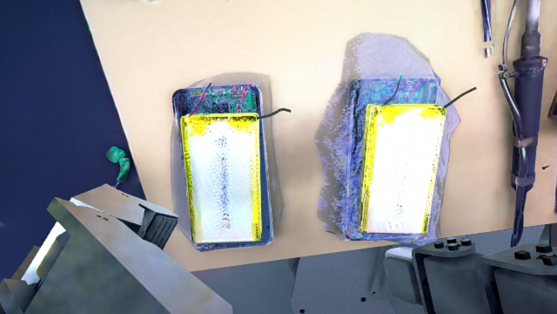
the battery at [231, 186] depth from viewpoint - 28.3 cm
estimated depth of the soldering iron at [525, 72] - 29.2 cm
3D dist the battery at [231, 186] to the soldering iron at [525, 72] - 26.7 cm
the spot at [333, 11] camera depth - 29.0 cm
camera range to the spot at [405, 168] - 28.4 cm
